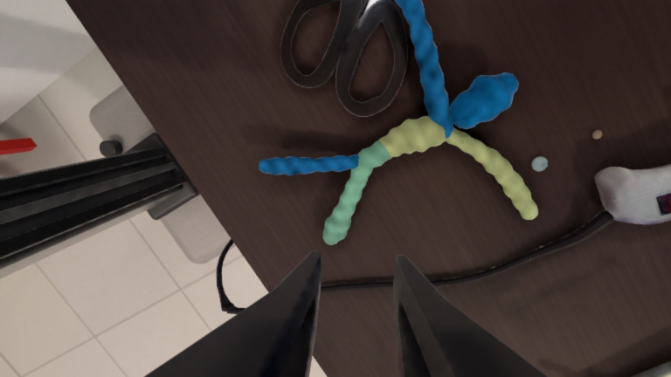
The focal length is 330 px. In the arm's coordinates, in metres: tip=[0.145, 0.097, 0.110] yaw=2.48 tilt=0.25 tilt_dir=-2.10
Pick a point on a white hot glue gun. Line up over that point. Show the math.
White hot glue gun: at (647, 197)
Spot straight below the gripper: (363, 200)
Gap right in the image ≈ 0.136 m
Gap up in the image ≈ 0.014 m
Image right, in the arm's axes = (cos(yaw), sin(yaw)) = (cos(2.48), sin(2.48)) = (-0.789, 0.614)
Image up, in the arm's axes = (-sin(yaw), cos(yaw)) = (-0.614, -0.789)
Move = gap right × image right + gap up × image up = 0.136 × (-0.789, 0.614) + 0.014 × (-0.614, -0.789) = (-0.116, 0.072) m
Target = tip + move = (0.145, 0.097) + (-0.116, 0.072) = (0.029, 0.169) m
Length of the move = √((-0.116)² + 0.072²) = 0.137 m
Lined up already (within 0.02 m)? 0.137 ≥ 0.02, so no
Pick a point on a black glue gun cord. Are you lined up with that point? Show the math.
Black glue gun cord: at (549, 249)
Spot straight below the gripper: (363, 200)
Gap right in the image ≈ 0.104 m
Gap up in the image ≈ -0.022 m
Image right, in the arm's axes = (cos(yaw), sin(yaw)) = (cos(2.48), sin(2.48)) = (-0.789, 0.614)
Image up, in the arm's axes = (-sin(yaw), cos(yaw)) = (-0.614, -0.789)
Move = gap right × image right + gap up × image up = 0.104 × (-0.789, 0.614) + (-0.022) × (-0.614, -0.789) = (-0.069, 0.081) m
Target = tip + move = (0.145, 0.097) + (-0.069, 0.081) = (0.076, 0.178) m
Length of the move = √((-0.069)² + 0.081²) = 0.106 m
Lined up (within 0.02 m)? 0.106 ≥ 0.02, so no
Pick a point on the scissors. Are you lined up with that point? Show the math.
Scissors: at (347, 33)
Spot straight below the gripper: (363, 200)
Gap right in the image ≈ -0.012 m
Gap up in the image ≈ 0.090 m
Image right, in the arm's axes = (cos(yaw), sin(yaw)) = (cos(2.48), sin(2.48)) = (-0.789, 0.614)
Image up, in the arm's axes = (-sin(yaw), cos(yaw)) = (-0.614, -0.789)
Move = gap right × image right + gap up × image up = -0.012 × (-0.789, 0.614) + 0.090 × (-0.614, -0.789) = (-0.046, -0.078) m
Target = tip + move = (0.145, 0.097) + (-0.046, -0.078) = (0.099, 0.019) m
Length of the move = √((-0.046)² + (-0.078)²) = 0.091 m
Lined up (within 0.02 m)? 0.091 ≥ 0.02, so no
